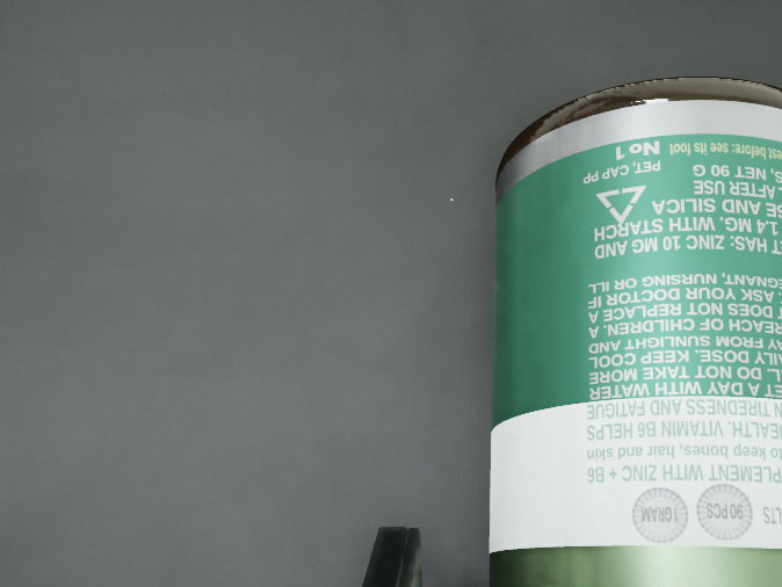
**depth of the surface at (439, 15)
Measure in meters. Answer in a sentence.**
The surface at (439, 15) appears at a camera distance of 0.218 metres.

**Sideways move to line up with the surface at (439, 15), please. Measure in meters. Answer in a sentence.**
I need to move sideways to line up with the surface at (439, 15), and the move is 0.043 metres left.

**Compute the up-down displacement of the surface at (439, 15) from the gripper's pointing axis in the tool frame. Measure in meters. Answer in a sentence.**
The end-effector-frame vertical offset from the gripper line to the surface at (439, 15) comes out to 0.100 metres up.

